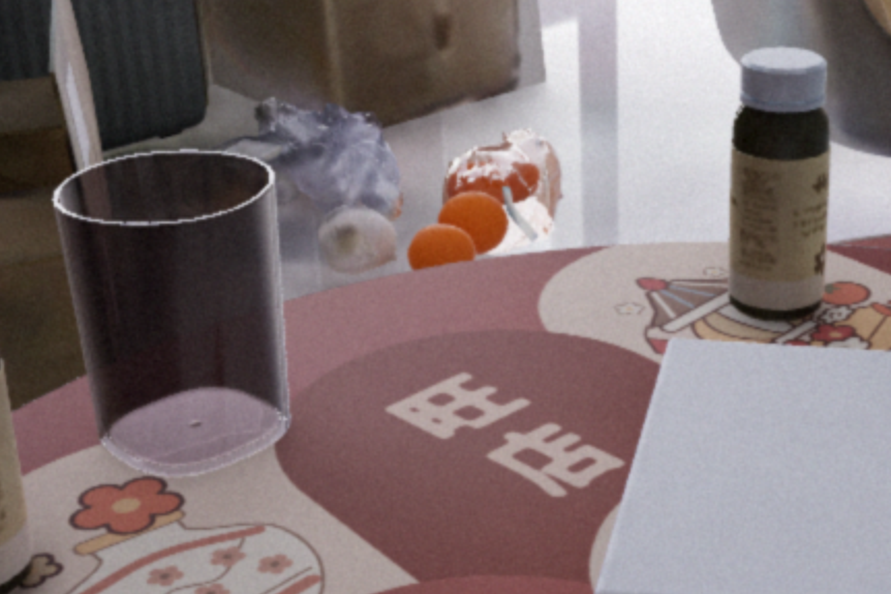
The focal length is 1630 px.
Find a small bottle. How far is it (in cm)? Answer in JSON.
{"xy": [786, 214], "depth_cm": 63.0}
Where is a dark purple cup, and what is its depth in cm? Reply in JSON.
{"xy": [137, 253], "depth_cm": 50.0}
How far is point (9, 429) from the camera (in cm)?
46.4
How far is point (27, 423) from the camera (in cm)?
56.9
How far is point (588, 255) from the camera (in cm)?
71.1
